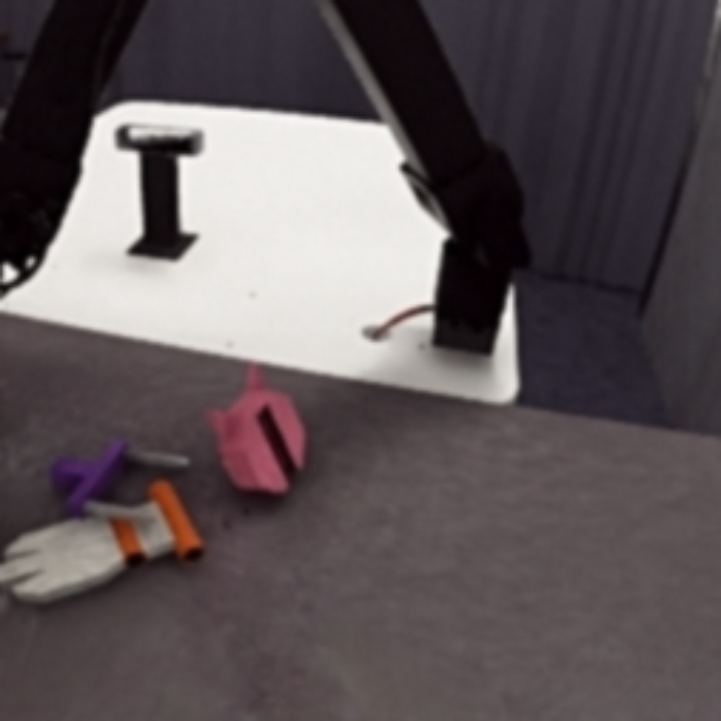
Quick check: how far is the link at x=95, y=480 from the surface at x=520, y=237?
32.8 cm
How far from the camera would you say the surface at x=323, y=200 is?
79.8 cm
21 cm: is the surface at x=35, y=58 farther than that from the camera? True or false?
true
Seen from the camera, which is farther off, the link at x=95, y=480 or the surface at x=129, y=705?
the link at x=95, y=480
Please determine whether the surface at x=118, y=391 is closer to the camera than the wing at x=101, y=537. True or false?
false
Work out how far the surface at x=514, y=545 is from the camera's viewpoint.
38.7 cm
